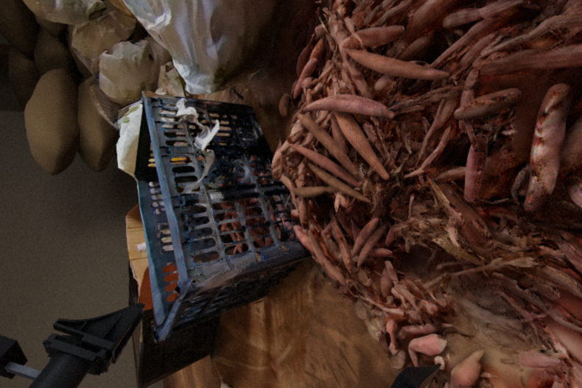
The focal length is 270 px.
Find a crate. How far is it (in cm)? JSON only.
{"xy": [248, 272], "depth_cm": 48.3}
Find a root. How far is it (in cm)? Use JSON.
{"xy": [472, 367], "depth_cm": 34.7}
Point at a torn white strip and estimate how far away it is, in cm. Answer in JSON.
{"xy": [199, 141], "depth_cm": 56.1}
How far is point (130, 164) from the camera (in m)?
1.147
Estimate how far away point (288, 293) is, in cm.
70.3
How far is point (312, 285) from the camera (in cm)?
62.3
